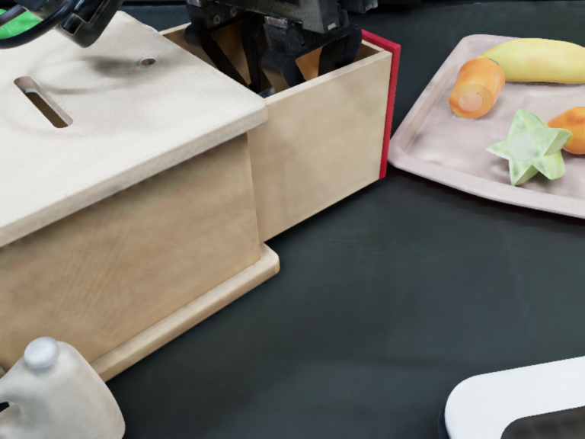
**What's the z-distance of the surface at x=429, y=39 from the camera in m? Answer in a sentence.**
It's roughly 0.515 m from the lens.

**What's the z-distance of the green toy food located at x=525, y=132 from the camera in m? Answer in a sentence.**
It's roughly 0.328 m from the lens.

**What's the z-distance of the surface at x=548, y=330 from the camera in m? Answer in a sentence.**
It's roughly 0.270 m from the lens.

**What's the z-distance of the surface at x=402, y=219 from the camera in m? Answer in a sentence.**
It's roughly 0.335 m from the lens.

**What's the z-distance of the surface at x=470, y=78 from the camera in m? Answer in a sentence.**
It's roughly 0.389 m from the lens.

